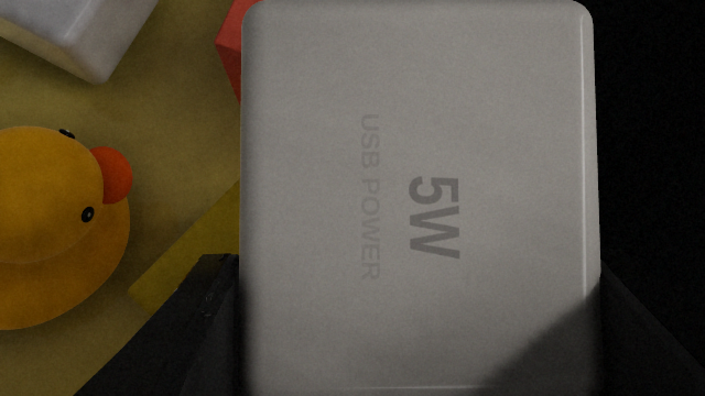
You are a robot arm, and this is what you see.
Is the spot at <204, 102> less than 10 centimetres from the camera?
No
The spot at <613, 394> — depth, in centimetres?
9.0
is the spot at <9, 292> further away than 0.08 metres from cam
Yes
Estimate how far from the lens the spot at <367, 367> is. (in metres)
0.091
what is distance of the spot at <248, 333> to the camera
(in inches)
3.6
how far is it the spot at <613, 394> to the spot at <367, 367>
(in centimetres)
2.9
